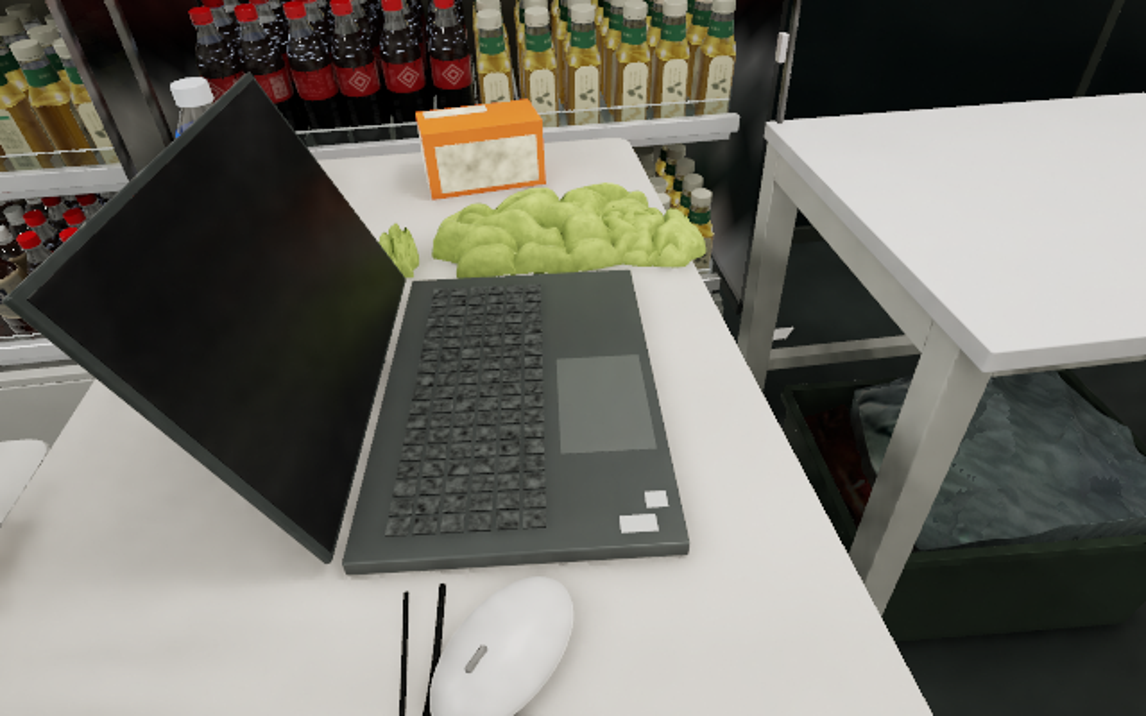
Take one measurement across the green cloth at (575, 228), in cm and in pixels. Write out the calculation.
Physical size ≈ 28.4 cm
Endpoints: (435, 235), (690, 223)
Apparent size = sqrt((690 - 435)^2 + (235 - 223)^2) = 255 px
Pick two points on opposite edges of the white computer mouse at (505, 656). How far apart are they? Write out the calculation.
Physical size ≈ 5.7 cm
Endpoints: (463, 622), (542, 685)
Apparent size = sqrt((542 - 463)^2 + (685 - 622)^2) = 101 px
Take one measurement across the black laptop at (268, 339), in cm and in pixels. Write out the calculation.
Physical size ≈ 23.1 cm
Endpoints: (125, 186), (363, 442)
Apparent size = sqrt((363 - 125)^2 + (442 - 186)^2) = 350 px
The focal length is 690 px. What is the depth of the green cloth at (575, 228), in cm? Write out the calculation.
Depth = focal length * physical size / apparent size = 690 * 28.4 / 255 = 76.8 cm
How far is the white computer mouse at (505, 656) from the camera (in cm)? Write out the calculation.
Depth = focal length * physical size / apparent size = 690 * 5.7 / 101 = 38.9 cm
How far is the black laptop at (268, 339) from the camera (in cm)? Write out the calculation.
Depth = focal length * physical size / apparent size = 690 * 23.1 / 350 = 45.5 cm
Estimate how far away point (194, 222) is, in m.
0.451
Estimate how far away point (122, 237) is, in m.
0.391
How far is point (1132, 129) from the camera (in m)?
1.020
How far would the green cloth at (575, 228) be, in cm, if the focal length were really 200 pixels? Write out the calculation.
Depth = focal length * physical size / apparent size = 200 * 28.4 / 255 = 22.3 cm
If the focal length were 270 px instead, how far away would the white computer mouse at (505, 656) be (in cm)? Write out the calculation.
Depth = focal length * physical size / apparent size = 270 * 5.7 / 101 = 15.2 cm
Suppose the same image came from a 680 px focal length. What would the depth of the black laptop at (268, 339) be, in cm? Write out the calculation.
Depth = focal length * physical size / apparent size = 680 * 23.1 / 350 = 44.9 cm
